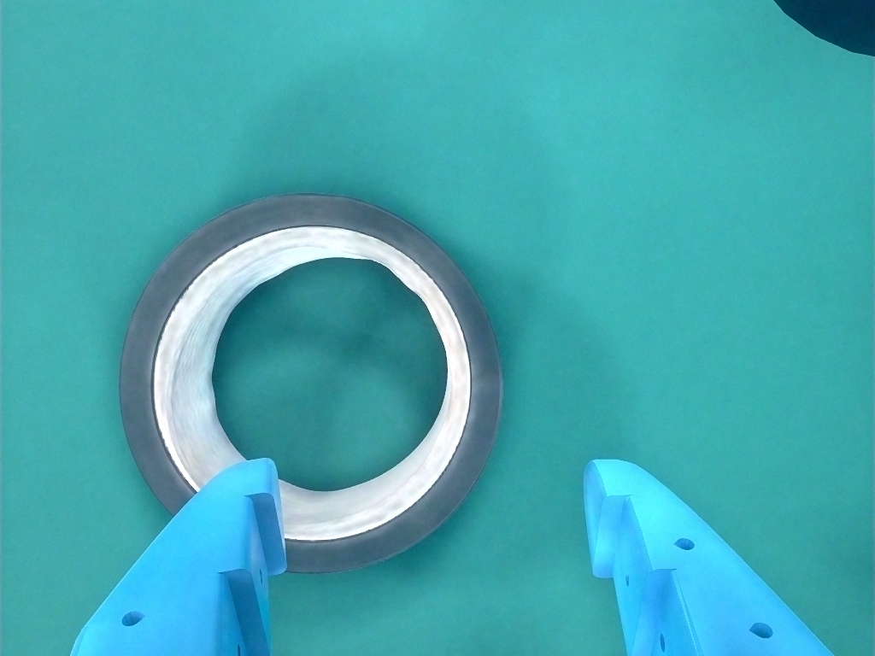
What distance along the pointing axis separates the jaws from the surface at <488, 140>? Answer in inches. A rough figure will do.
The surface at <488, 140>: 2 inches.

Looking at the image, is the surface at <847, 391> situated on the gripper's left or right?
Hmm, right.

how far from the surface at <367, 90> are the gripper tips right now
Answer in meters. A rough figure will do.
The surface at <367, 90> is 0.07 meters away.

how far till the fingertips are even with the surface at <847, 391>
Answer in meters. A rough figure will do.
Roughly 0.04 meters ahead of the tips.

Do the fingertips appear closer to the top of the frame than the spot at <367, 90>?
No.

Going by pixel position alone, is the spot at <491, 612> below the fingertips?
Yes.

